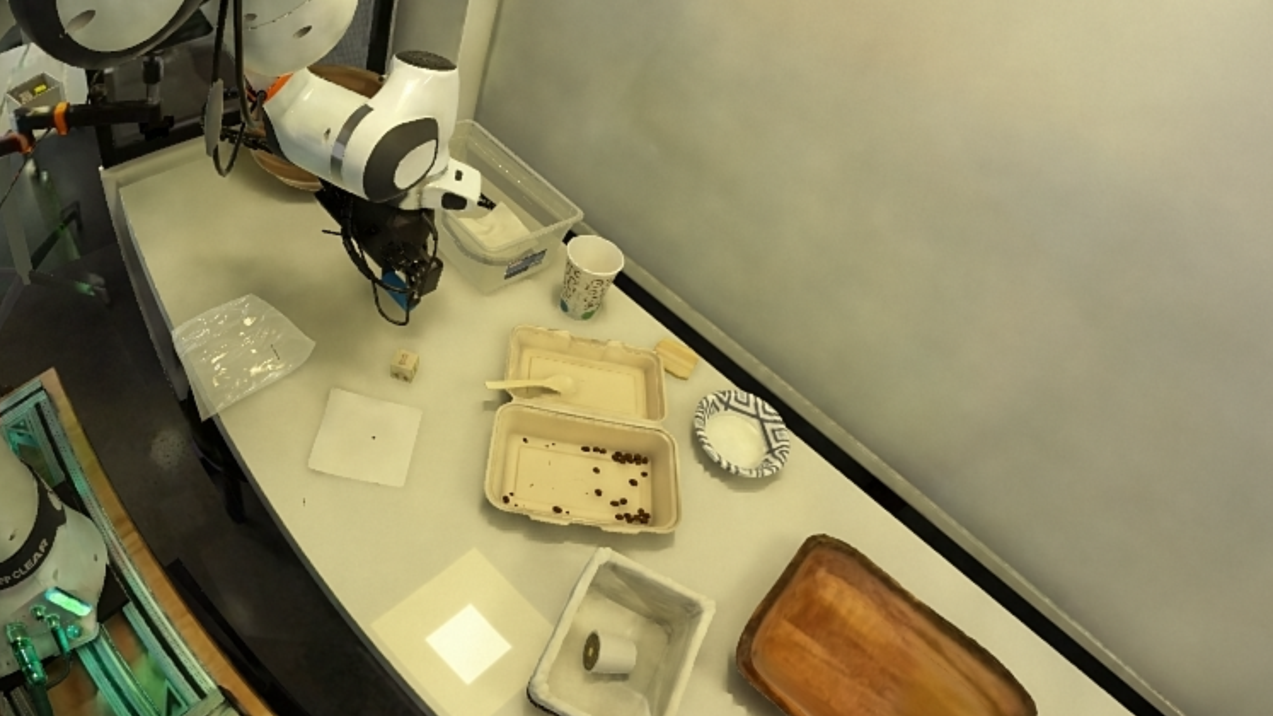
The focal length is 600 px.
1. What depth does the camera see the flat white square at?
699 mm
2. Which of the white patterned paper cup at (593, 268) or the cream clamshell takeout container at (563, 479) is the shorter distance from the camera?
The cream clamshell takeout container
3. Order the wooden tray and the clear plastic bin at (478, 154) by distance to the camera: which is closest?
The wooden tray
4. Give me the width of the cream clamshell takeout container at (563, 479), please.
244 mm
